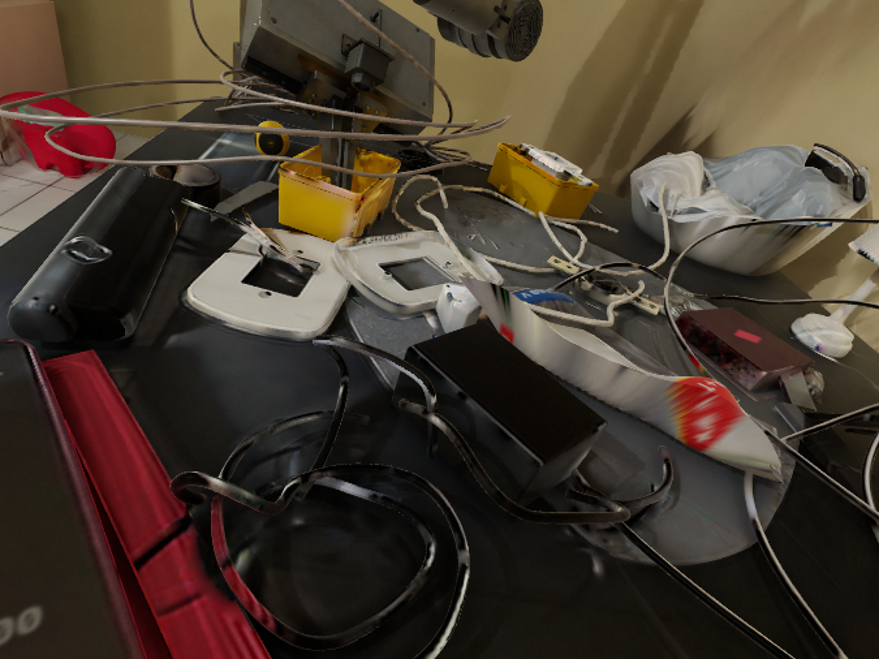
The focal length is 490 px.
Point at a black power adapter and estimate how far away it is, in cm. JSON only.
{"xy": [505, 405], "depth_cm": 21.4}
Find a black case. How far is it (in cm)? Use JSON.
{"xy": [89, 298], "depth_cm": 23.0}
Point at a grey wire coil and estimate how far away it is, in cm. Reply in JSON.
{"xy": [29, 117], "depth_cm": 23.6}
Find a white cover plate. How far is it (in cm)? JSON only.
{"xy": [263, 306], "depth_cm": 28.6}
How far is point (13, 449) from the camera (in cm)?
15.7
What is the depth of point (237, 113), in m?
0.562
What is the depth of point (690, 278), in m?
0.501
